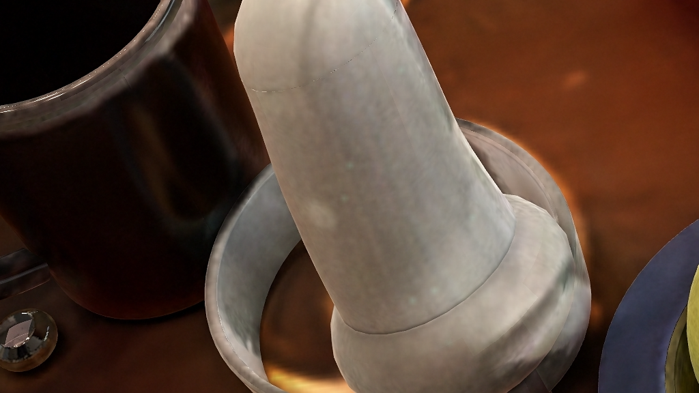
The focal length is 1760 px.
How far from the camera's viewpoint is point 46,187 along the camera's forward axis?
41.5 cm

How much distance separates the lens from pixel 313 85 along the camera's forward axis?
33.8 cm

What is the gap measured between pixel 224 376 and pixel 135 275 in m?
0.034

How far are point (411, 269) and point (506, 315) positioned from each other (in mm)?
23

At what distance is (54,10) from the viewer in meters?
0.463

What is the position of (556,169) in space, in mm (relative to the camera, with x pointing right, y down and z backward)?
(53, -7, -453)

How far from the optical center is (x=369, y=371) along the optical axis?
1.240ft

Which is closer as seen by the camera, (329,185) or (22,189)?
(329,185)

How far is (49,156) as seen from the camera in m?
0.406

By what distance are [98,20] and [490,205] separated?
5.64 inches

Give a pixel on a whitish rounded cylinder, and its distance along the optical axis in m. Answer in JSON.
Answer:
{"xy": [368, 169], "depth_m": 0.350}

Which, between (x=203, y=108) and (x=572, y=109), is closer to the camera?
(x=203, y=108)

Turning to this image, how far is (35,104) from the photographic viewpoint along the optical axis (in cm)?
39.4

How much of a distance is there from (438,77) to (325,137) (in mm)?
147

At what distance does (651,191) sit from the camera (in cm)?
44.0

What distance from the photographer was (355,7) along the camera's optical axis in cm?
33.5

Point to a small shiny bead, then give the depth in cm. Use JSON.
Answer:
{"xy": [27, 331], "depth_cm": 46.0}

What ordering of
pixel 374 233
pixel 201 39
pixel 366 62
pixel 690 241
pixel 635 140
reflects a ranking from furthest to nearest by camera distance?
pixel 635 140 > pixel 201 39 > pixel 690 241 > pixel 374 233 > pixel 366 62

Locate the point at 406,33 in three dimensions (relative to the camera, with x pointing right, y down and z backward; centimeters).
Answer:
(1.1, -3.2, -34.7)
